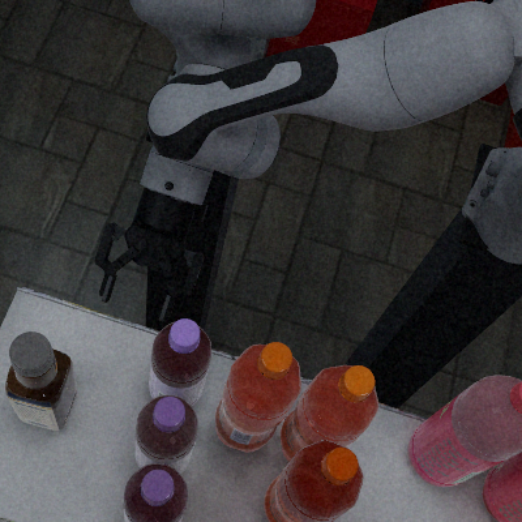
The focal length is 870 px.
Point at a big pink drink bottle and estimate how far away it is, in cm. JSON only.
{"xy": [456, 448], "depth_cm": 91.2}
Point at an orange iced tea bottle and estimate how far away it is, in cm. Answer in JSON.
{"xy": [247, 420], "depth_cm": 89.4}
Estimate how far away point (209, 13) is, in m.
1.153
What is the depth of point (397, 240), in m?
2.912
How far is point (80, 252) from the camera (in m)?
2.732
